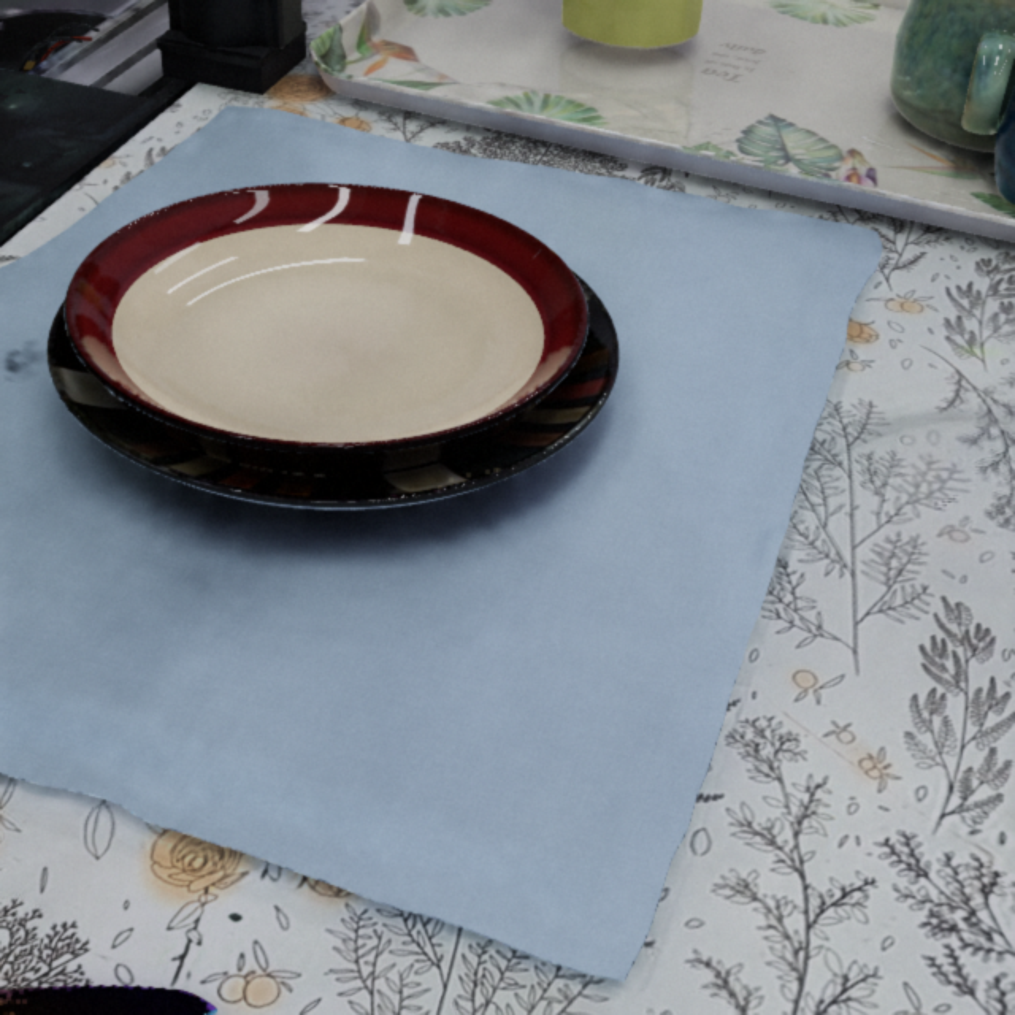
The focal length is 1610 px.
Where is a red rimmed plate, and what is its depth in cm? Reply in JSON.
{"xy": [176, 306], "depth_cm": 66.3}
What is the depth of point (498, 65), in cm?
93.3
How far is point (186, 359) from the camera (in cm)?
63.6
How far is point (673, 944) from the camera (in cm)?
45.4
